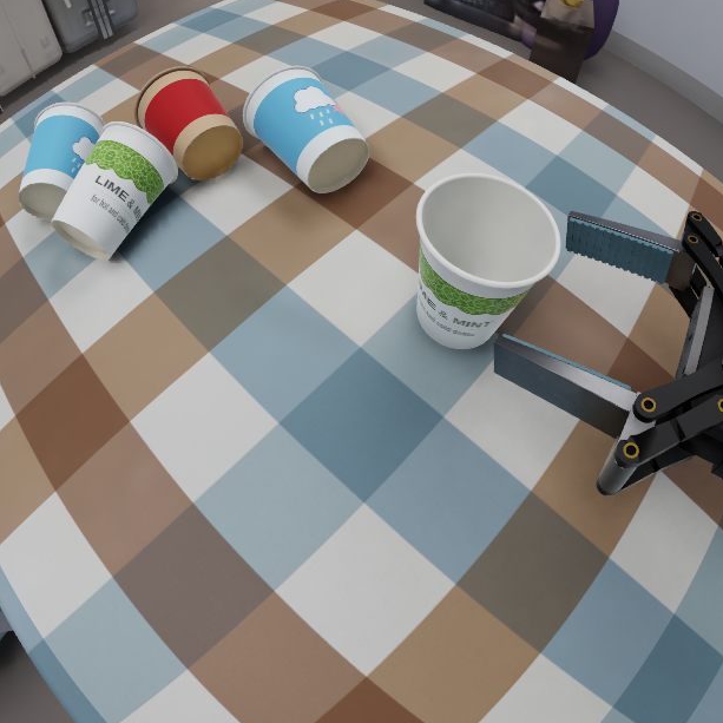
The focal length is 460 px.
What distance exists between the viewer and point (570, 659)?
0.191 metres

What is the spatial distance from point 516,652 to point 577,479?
0.331 feet

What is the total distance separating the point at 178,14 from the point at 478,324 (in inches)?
77.09

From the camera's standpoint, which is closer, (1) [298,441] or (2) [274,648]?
(2) [274,648]

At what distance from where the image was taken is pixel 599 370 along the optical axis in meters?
0.262

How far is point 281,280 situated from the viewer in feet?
0.930

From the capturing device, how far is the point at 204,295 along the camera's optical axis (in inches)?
10.92

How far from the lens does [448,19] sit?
1.325 meters

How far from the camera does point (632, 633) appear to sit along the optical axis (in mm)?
195

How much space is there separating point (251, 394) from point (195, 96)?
22.7cm

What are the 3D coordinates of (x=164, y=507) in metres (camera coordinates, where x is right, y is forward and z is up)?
(-0.105, 0.222, -0.080)

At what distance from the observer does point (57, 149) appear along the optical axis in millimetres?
269

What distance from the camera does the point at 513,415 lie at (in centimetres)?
24.9

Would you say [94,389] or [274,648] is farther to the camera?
[94,389]

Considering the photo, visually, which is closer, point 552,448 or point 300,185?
point 552,448

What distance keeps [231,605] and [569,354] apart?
24.1cm

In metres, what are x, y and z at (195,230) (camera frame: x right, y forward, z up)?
(-0.118, 0.300, 0.093)

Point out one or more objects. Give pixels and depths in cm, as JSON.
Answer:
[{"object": "red paper cup", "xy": [184, 104], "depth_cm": 27.9}, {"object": "blue white paper cup", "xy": [302, 138], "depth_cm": 27.5}, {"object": "white green paper cup", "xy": [506, 252], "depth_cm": 24.8}]
